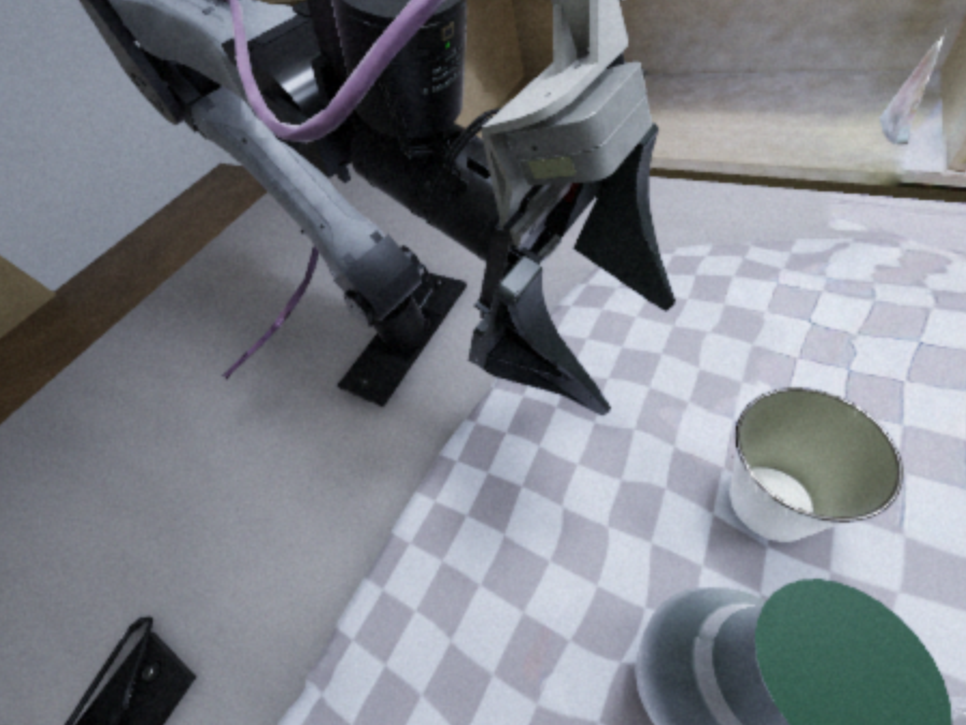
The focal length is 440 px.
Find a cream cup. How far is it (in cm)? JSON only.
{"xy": [814, 437], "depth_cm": 30.7}
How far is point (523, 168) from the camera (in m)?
0.18
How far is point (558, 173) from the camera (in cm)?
16.6
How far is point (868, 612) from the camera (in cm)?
9.3
